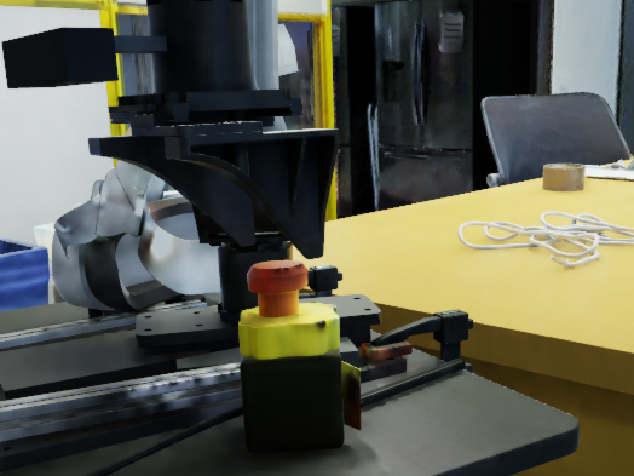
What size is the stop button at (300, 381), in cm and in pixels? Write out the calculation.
Physical span ≈ 12.6 cm
Edges: (293, 260), (305, 450)
Apparent span = √((305 - 293)² + (450 - 260)²) = 190 px
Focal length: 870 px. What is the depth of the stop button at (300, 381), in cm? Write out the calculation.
Depth = focal length · physical span / apparent span = 870 · 12.6 / 190 = 57.7 cm
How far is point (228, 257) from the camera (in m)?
0.693
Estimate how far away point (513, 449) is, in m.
0.578
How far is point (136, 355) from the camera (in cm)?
68.6
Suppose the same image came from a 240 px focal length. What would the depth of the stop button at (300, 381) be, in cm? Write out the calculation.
Depth = focal length · physical span / apparent span = 240 · 12.6 / 190 = 15.9 cm
